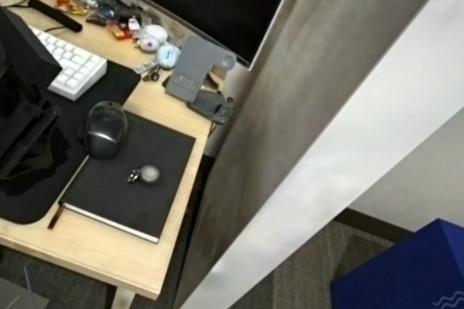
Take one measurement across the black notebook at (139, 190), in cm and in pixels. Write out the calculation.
True size ≈ 14.9 cm
Edge pixels: (81, 167), (173, 203)
Size in pixels = √((173 − 81)² + (203 − 167)²) = 99 px
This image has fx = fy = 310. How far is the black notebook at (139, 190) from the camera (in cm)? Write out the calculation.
Distance = focal length × true size / size in pixels = 310 × 14.9 / 99 = 46.7 cm
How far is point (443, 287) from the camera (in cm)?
82.0
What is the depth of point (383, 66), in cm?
32.5
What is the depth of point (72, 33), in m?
0.725
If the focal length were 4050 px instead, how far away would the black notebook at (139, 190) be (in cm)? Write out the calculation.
Distance = focal length × true size / size in pixels = 4050 × 14.9 / 99 = 609.5 cm
